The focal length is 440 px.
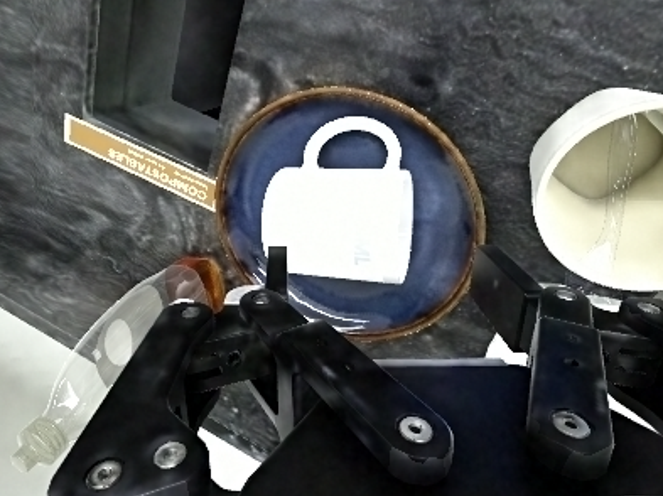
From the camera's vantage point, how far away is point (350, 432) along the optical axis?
0.083 m

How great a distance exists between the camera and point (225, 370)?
117 millimetres

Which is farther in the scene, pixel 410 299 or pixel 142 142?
pixel 142 142

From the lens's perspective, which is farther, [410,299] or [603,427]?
[410,299]

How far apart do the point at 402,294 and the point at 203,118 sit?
0.332 meters

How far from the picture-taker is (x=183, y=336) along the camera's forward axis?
10.3 cm

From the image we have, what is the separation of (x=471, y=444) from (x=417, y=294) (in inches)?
12.02

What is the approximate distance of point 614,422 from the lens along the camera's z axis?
8.9 centimetres

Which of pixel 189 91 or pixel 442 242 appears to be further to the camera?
pixel 189 91

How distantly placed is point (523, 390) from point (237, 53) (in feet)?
1.109

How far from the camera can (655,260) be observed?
24.9 cm

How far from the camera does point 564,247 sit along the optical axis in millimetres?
253

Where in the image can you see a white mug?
(360, 221)

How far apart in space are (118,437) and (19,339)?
440 millimetres

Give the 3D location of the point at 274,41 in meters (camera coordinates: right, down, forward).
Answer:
(-0.046, -0.164, 0.338)

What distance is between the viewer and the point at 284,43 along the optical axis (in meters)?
0.336

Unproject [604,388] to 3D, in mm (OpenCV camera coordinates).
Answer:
(49, 25, 86)

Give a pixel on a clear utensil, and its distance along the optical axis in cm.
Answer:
(598, 269), 23.7 cm

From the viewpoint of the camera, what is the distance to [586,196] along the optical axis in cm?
31.9
